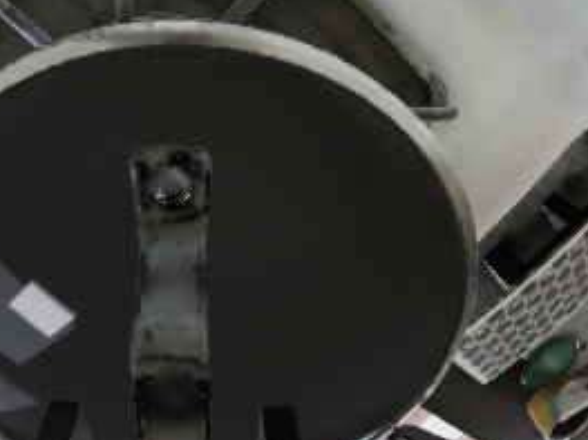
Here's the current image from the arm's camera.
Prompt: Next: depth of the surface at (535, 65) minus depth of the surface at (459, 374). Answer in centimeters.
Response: -34.2 centimeters

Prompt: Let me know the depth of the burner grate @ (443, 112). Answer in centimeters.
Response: 21.0 centimeters

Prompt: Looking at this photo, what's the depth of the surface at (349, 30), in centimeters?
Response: 22.7 centimeters

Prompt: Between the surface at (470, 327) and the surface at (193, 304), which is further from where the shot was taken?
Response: the surface at (470, 327)

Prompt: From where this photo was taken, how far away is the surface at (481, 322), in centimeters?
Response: 45.3 centimeters

